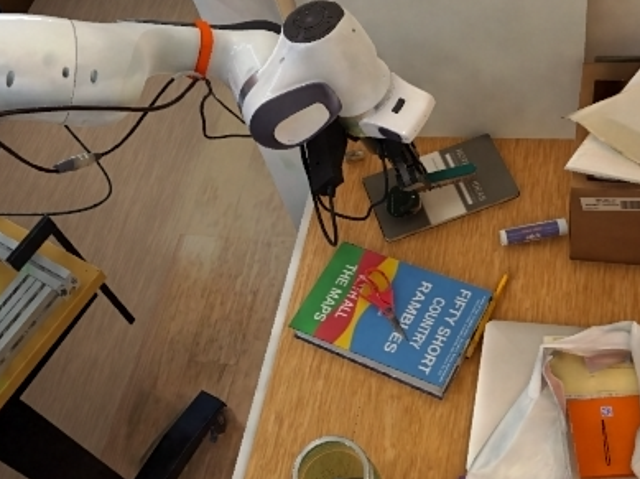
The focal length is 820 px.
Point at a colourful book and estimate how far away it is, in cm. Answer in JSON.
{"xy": [423, 302], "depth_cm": 112.0}
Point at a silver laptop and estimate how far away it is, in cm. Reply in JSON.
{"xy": [496, 377], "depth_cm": 105.3}
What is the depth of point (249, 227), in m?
2.258
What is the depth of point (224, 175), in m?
2.385
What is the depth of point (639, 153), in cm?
97.7
